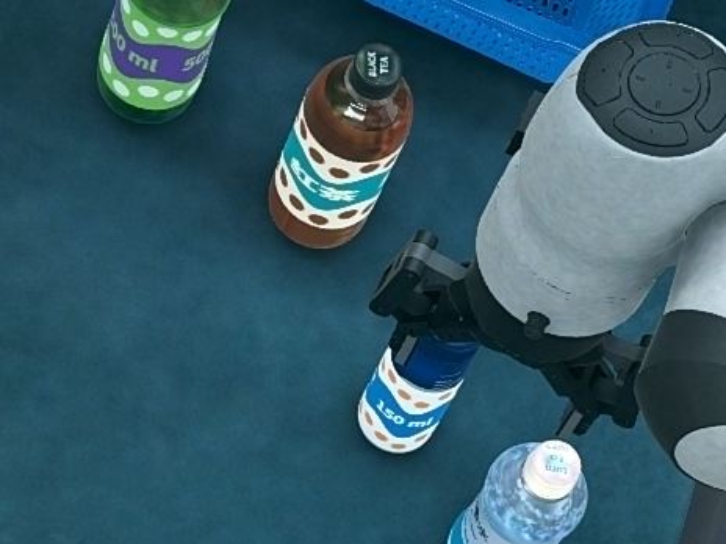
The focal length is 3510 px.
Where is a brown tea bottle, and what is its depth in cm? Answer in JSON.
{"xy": [315, 208], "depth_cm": 213.3}
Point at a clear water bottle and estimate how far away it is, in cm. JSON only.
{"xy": [504, 536], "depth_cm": 202.9}
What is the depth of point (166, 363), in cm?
213.7
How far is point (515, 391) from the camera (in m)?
2.186
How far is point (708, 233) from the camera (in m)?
1.571
